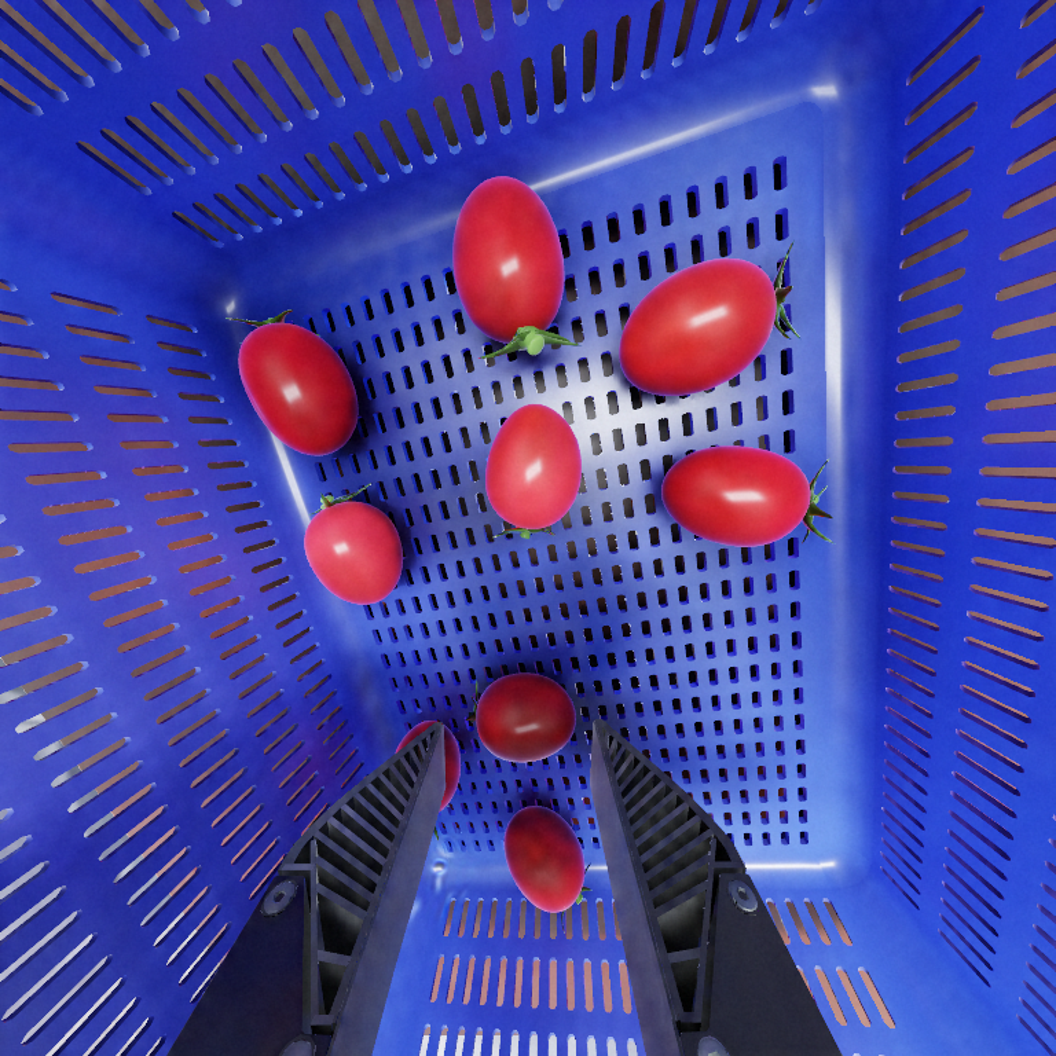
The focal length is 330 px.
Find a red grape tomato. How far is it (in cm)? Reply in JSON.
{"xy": [502, 722], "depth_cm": 11.2}
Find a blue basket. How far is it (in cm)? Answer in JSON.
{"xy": [894, 843], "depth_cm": 11.9}
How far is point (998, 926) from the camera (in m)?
0.093
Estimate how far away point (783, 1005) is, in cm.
5.4
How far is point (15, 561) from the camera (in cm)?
7.2
